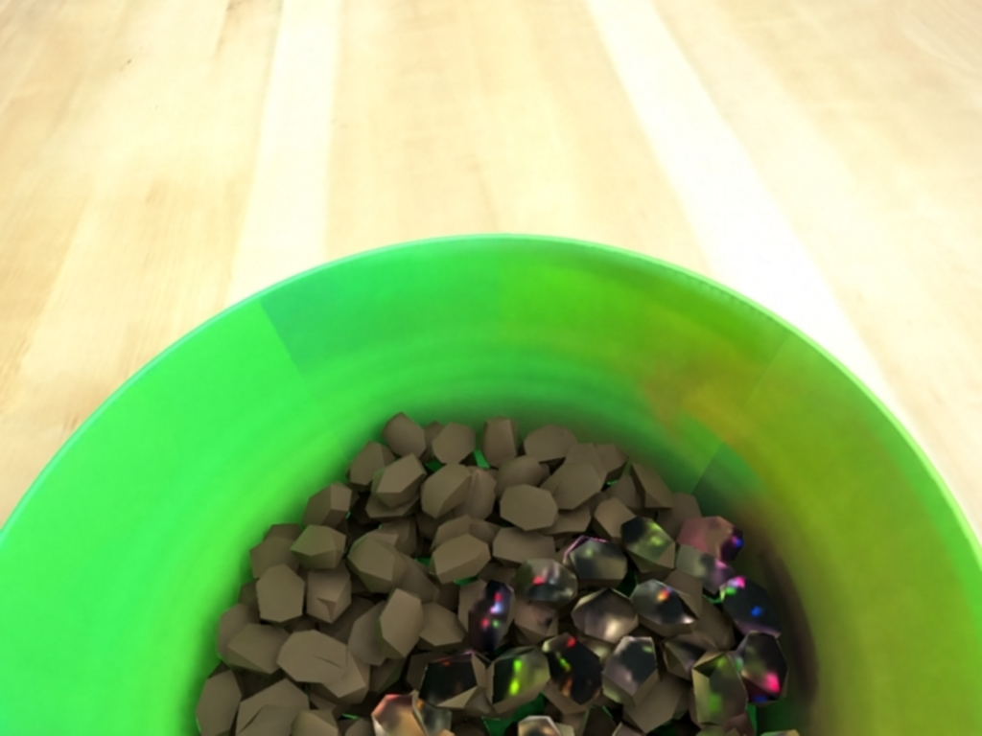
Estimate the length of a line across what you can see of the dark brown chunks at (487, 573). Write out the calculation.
Real size ≈ 7.8 cm
Endpoints: (253, 573), (735, 573)
Size in pixels = 735 - 253 = 482 px
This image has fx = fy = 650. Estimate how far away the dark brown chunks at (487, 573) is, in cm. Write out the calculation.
Depth = focal length · real size / size in pixels = 650 · 7.8 / 482 = 10.5 cm
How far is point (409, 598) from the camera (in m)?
0.101
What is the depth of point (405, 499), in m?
0.114
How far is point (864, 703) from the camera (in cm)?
8.4
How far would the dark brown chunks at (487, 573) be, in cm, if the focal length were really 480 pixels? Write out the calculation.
Depth = focal length · real size / size in pixels = 480 · 7.8 / 482 = 7.8 cm
